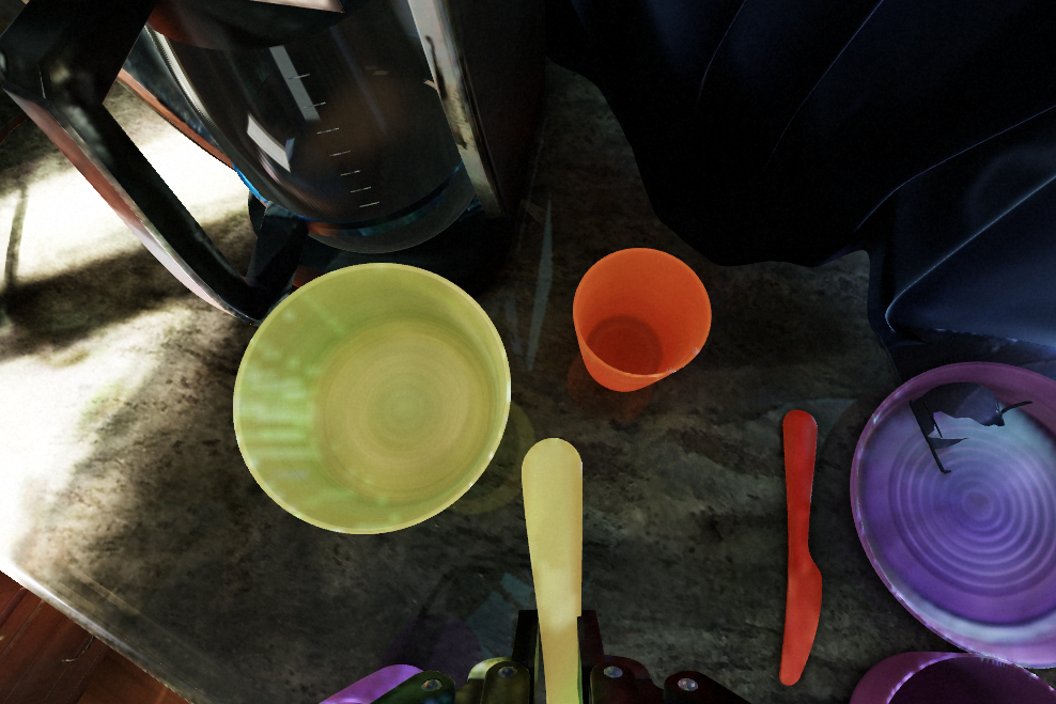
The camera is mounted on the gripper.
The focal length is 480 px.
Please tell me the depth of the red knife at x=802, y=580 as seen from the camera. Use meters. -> 0.310
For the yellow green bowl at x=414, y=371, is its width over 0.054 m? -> yes
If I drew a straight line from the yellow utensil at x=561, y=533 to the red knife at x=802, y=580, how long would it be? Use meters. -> 0.222
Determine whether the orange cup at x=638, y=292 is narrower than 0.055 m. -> no
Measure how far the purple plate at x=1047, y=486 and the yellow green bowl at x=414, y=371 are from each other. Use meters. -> 0.417
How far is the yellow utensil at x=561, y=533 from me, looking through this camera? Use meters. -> 0.172
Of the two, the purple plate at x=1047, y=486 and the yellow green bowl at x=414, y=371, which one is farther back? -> purple plate
